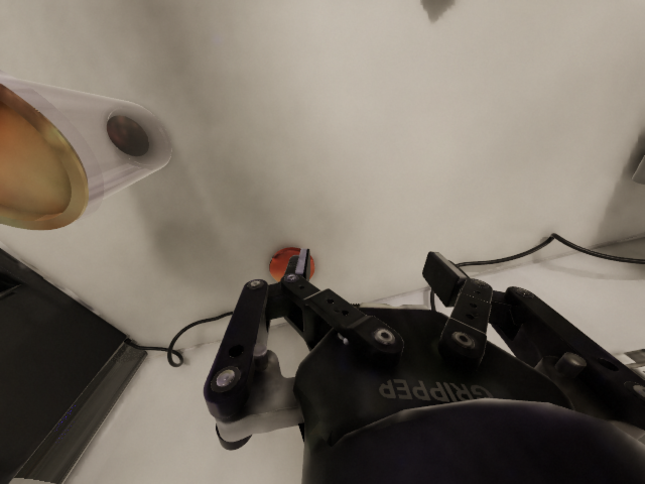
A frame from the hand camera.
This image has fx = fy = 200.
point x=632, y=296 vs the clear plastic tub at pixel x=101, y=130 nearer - The clear plastic tub at pixel x=101, y=130
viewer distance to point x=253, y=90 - 22 centimetres
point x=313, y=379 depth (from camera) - 6 centimetres
